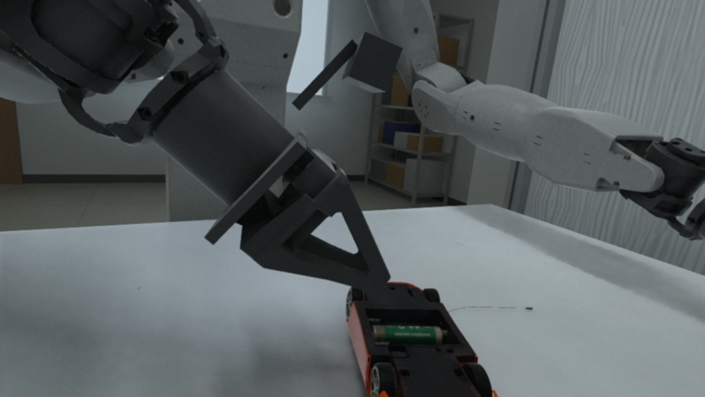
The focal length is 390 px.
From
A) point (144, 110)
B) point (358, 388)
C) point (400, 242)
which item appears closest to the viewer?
point (144, 110)

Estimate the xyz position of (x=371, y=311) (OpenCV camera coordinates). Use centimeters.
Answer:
(1.4, 8.4, 29.5)

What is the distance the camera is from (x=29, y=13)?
0.582 feet

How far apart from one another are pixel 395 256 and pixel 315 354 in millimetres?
230

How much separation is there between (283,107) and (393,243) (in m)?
0.302

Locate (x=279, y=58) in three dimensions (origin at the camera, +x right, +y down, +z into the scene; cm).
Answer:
(-11.3, -21.8, 61.3)

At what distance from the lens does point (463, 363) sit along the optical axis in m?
0.266

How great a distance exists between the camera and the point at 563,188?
778 millimetres

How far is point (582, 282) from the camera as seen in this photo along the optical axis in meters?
0.472

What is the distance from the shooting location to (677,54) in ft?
1.990

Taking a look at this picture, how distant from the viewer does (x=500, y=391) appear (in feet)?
0.890

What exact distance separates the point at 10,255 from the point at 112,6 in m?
0.361

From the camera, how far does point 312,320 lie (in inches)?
13.34

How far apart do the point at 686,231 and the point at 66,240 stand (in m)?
0.669

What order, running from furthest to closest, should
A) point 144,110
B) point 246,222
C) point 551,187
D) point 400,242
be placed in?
point 551,187 > point 400,242 > point 246,222 > point 144,110

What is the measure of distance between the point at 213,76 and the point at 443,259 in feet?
1.257

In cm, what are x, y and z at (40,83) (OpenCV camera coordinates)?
(-18.7, -6.9, 23.6)

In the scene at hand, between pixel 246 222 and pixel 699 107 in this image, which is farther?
pixel 699 107

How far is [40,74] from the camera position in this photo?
0.752 ft

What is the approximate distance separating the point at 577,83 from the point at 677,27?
164 millimetres

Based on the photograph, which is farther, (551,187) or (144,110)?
(551,187)

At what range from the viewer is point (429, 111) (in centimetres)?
75.9

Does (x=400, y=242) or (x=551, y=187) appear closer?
(x=400, y=242)
